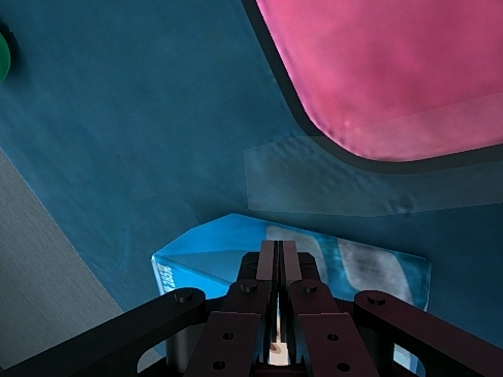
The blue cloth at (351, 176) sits 6 cm from the gripper's fingertips.
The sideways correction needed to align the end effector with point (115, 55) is 9 cm to the left.
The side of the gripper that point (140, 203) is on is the left.
